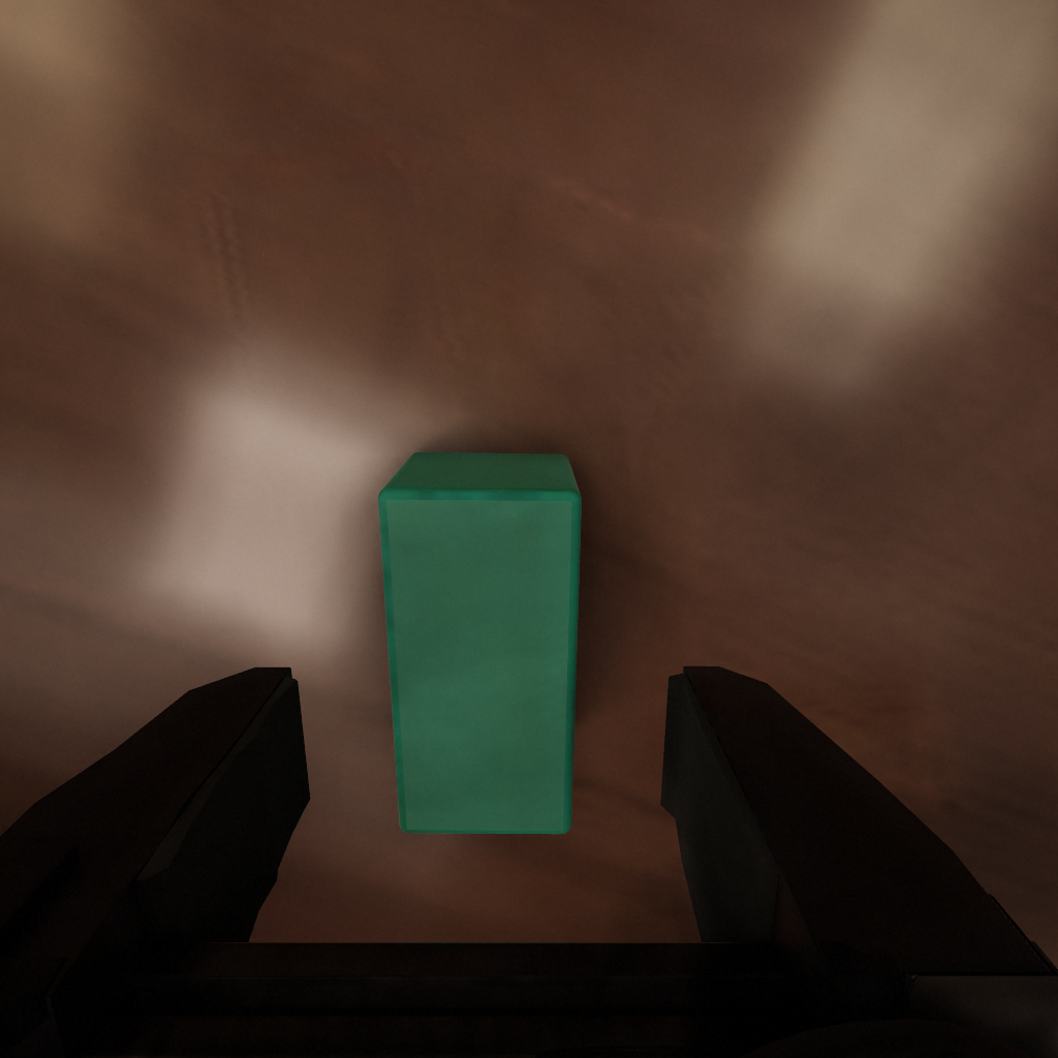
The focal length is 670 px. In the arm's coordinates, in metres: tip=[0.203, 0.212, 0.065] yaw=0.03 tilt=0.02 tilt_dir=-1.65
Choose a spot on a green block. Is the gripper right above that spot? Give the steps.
Green block: at (517, 553)
Spot straight below the gripper: (493, 693)
Error right in the image ~ 0.004 m
Error up in the image ~ 0.023 m
Image right, in the arm's axes = (cos(yaw), sin(yaw)) = (cos(0.03), sin(0.03)) = (1.000, 0.030)
Image up, in the arm's axes = (-sin(yaw), cos(yaw)) = (-0.030, 1.000)
Move = error right * image right + error up * image up = 0.004 * (1.000, 0.030) + 0.023 * (-0.030, 1.000) = (0.003, 0.023) m
Target = tip + move = (0.203, 0.212) + (0.003, 0.023) = (0.206, 0.235) m
Length of the move = sqrt(0.003**2 + 0.023**2) = 0.023 m
Lined up (within 0.02 m)? 0.023 >= 0.02, so no
